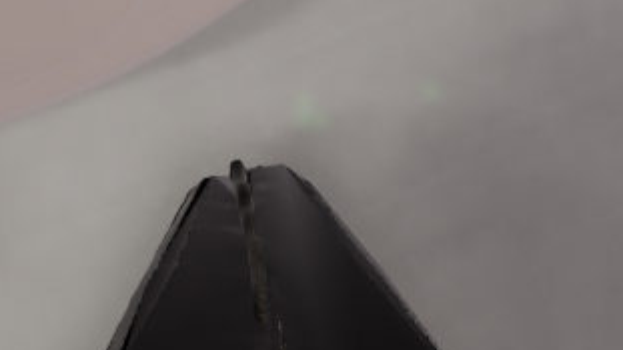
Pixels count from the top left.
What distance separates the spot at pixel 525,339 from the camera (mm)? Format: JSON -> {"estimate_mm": 111}
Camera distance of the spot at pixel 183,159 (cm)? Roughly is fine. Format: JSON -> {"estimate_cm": 11}
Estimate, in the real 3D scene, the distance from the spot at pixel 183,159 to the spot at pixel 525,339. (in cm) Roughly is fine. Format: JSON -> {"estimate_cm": 3}
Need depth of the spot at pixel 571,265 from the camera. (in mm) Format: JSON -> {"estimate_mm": 114}
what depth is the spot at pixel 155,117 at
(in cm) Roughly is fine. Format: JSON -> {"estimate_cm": 11}
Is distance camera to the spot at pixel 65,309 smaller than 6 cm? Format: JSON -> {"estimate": false}
